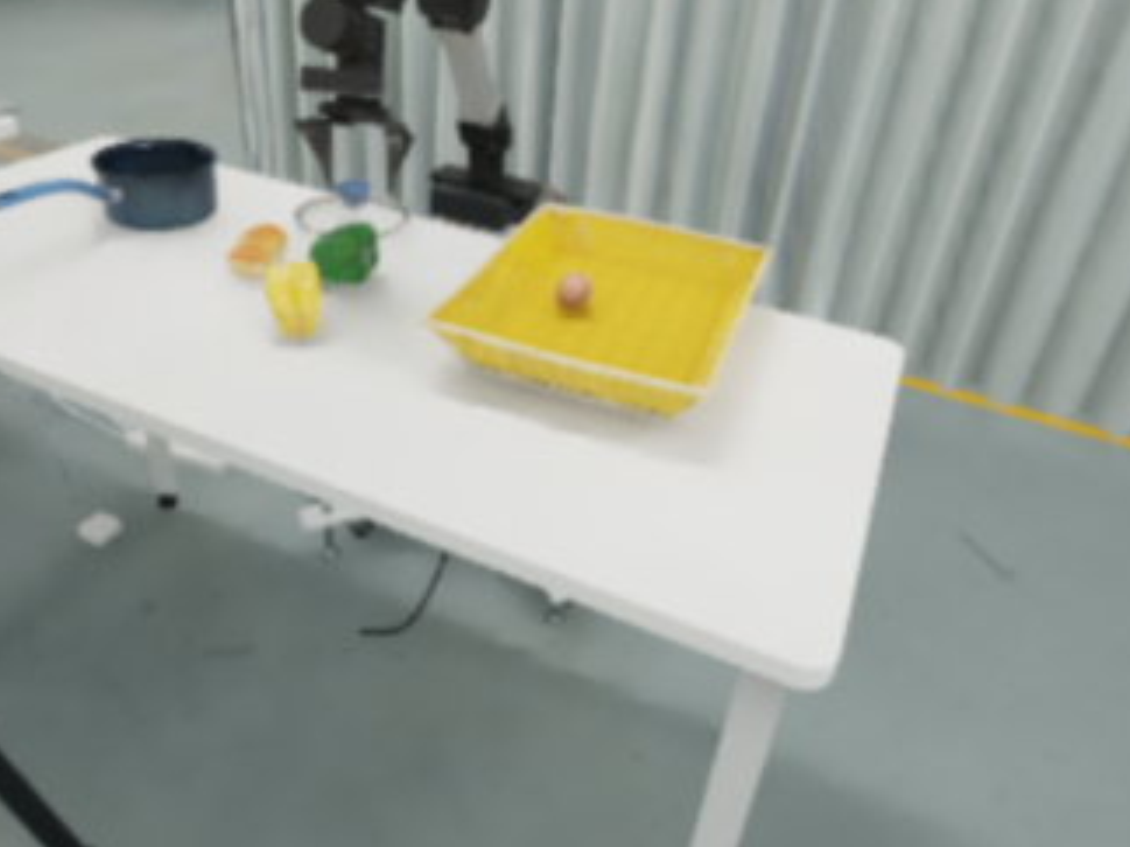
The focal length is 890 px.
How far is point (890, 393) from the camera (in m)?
1.06
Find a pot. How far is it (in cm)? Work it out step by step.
Pixel: (127, 201)
Endpoints: (20, 185), (216, 185)
Size in pixels = 216 − 20 = 196 px
Real size ≈ 25.6 cm
Distance = focal length × real size / size in pixels = 890 × 25.6 / 196 = 116.2 cm
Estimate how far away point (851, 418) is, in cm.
100.8
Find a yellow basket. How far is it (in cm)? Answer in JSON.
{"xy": [634, 288], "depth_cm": 122.1}
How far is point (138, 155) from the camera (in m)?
1.37
